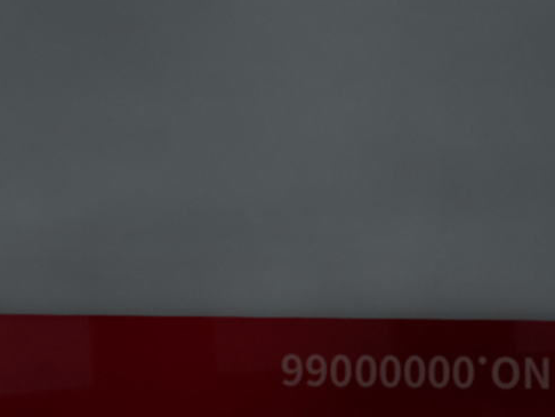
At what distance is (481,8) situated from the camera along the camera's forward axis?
0.078 meters

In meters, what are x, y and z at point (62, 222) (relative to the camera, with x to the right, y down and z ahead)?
(-0.023, 0.001, 0.093)

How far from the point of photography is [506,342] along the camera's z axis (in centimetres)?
9.7

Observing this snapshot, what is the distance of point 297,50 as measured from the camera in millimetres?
81

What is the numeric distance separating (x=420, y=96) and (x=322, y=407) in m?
0.037

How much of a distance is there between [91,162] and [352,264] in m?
0.029

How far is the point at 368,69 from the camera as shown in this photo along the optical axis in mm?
82

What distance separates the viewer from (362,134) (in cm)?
8.6

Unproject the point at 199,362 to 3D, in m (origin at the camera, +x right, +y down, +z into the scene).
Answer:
(-0.009, 0.017, 0.098)

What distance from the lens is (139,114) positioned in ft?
0.280

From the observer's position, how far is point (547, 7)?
77 millimetres

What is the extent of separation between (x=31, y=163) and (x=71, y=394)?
27 millimetres

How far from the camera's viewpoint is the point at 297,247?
0.307 ft

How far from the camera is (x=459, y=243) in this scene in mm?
92

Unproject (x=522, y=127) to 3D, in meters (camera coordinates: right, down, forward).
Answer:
(0.024, -0.008, 0.084)

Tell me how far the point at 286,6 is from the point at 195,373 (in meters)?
0.042
